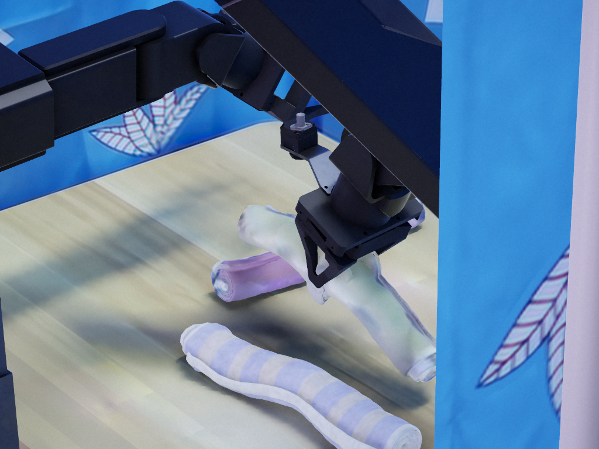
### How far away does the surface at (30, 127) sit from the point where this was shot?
1.80 meters

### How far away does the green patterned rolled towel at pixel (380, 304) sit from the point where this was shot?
1.83 meters

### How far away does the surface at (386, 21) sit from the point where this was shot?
1.32 meters

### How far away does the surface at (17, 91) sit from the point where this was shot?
1.78 meters

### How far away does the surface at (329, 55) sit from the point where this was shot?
1.32 meters

